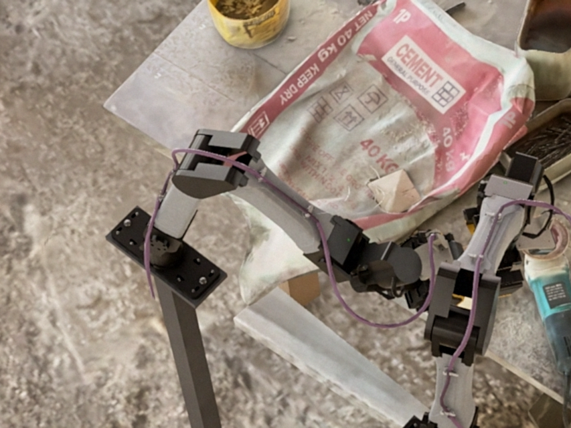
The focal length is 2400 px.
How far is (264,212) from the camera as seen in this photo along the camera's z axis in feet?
12.21

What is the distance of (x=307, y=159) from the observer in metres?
4.16

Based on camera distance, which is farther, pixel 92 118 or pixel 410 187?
pixel 92 118

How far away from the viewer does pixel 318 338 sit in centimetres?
461.0

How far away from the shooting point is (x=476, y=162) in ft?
13.31

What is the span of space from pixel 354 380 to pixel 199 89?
0.68 meters

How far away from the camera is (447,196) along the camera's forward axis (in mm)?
4069

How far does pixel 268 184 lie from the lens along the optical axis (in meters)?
3.67

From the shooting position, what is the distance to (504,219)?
11.796 feet

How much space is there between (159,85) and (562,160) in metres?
0.73

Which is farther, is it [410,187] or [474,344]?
[410,187]

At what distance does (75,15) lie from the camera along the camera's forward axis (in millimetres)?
5239

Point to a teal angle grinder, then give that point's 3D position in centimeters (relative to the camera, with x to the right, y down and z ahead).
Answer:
(568,330), at (45.9, 18.8, 390.1)

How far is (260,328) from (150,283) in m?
0.74

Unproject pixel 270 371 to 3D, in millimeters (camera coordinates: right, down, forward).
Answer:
(-29, 315, 4813)

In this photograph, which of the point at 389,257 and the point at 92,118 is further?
the point at 92,118

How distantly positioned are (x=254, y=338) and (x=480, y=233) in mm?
1352

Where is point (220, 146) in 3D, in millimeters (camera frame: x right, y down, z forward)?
(-100, -103, 3687)
